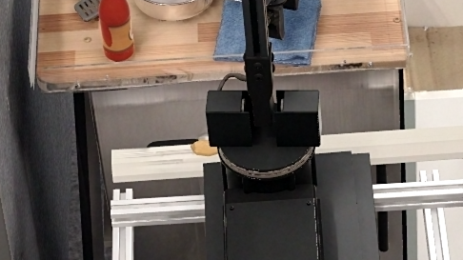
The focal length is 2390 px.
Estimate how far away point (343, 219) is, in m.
2.367
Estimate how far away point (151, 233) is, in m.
2.751
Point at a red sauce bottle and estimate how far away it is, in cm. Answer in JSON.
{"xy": [118, 11], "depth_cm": 253.4}
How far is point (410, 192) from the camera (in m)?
2.395
